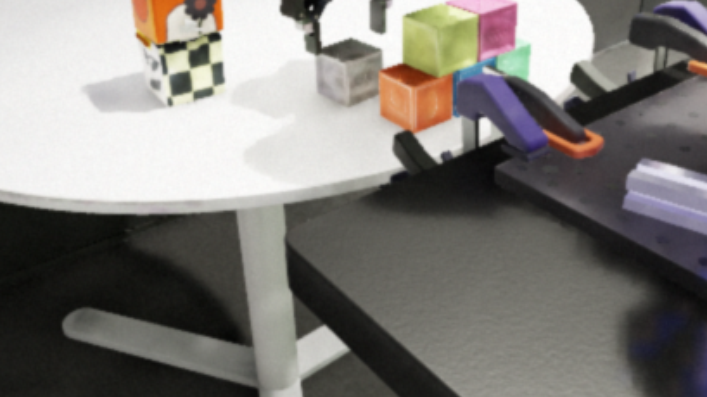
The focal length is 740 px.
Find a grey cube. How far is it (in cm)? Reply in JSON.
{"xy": [353, 80], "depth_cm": 80.3}
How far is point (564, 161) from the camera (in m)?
0.494
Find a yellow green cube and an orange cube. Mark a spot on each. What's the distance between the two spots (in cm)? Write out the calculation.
Yellow green cube: at (438, 31), depth ≈ 71.1 cm
Orange cube: at (412, 106), depth ≈ 72.9 cm
Gap across the image ≈ 7.4 cm
Depth gap = 72.9 - 71.1 = 1.8 cm
Total distance = sqrt(gap across the image^2 + depth gap^2) = sqrt(7.4^2 + 1.8^2) = 7.6 cm
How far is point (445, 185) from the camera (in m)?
0.500
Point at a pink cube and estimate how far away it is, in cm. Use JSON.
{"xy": [500, 26], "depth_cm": 76.6}
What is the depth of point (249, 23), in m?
1.073
